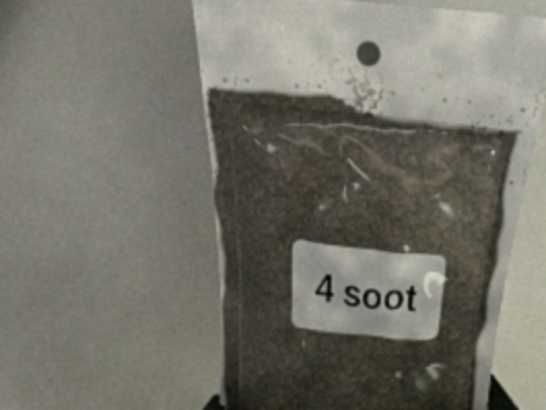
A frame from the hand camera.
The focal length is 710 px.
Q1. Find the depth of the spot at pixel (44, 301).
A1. 8.1 inches

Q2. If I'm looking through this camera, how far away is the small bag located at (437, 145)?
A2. 4.1 inches

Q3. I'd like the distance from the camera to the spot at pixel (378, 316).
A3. 4.5 inches

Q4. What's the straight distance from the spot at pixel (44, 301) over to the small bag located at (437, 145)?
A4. 5.5 inches

